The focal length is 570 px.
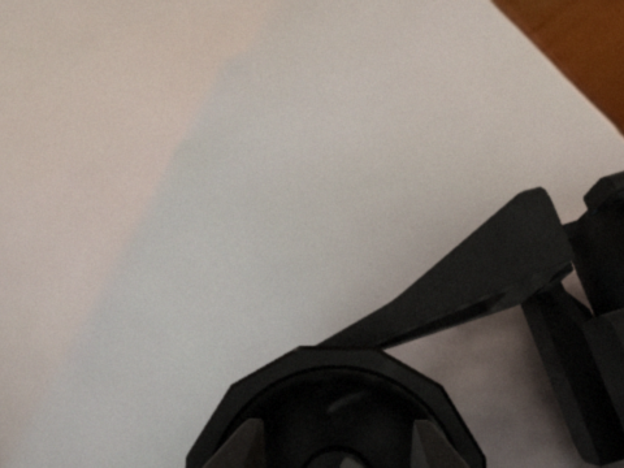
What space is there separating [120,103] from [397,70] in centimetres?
12.0

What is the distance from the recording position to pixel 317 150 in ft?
0.79

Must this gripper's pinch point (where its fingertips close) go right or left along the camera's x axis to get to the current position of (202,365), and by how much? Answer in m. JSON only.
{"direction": "left", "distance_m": 0.045}

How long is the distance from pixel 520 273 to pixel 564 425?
0.10 meters

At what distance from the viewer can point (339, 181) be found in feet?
0.77

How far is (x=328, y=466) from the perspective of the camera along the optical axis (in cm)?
12.1

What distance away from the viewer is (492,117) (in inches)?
9.44

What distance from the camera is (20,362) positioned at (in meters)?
0.22

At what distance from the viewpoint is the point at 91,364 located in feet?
0.71

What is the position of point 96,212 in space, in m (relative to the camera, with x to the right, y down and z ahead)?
(-0.086, -0.009, 0.236)

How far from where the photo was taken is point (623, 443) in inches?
6.23

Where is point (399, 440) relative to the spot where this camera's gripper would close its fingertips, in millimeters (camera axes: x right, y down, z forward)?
(14, 6, 19)

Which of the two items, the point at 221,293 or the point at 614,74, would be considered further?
the point at 614,74

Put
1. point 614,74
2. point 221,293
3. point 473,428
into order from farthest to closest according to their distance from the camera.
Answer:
1. point 614,74
2. point 221,293
3. point 473,428

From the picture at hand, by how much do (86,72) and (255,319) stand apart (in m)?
0.13

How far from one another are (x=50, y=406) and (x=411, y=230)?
0.15 metres

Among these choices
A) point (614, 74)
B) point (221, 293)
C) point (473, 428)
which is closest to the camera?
point (473, 428)

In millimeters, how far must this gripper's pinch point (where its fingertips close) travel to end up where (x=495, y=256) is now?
59

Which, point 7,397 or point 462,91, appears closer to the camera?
point 7,397

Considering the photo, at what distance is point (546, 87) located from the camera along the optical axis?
24.3 cm

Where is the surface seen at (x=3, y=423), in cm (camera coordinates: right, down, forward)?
(-11.0, 6.7, 21.2)

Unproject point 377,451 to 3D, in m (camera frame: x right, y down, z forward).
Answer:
(0.014, 0.048, 0.125)

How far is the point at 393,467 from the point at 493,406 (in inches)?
3.68

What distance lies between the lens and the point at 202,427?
20.8 cm

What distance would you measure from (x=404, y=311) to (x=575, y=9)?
19.1cm

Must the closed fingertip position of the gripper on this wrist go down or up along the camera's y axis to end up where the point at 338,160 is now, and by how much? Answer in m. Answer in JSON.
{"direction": "up", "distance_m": 0.070}

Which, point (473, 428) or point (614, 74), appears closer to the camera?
point (473, 428)
